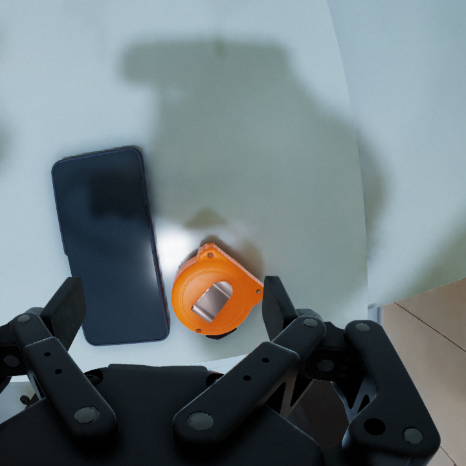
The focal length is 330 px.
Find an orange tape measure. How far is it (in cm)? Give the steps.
Location: (208, 291)
Endpoints: (185, 326), (238, 262)
Size in pixels = sqrt((238 - 185)^2 + (326 - 262)^2) = 83 px
Real size ≈ 6.8 cm
Distance from the camera = focal length * real size / size in pixels = 330 * 6.8 / 83 = 27.0 cm
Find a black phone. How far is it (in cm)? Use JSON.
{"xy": [101, 200], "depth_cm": 25.9}
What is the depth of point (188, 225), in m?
0.28
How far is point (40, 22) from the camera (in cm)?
23.7
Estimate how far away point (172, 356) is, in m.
0.30
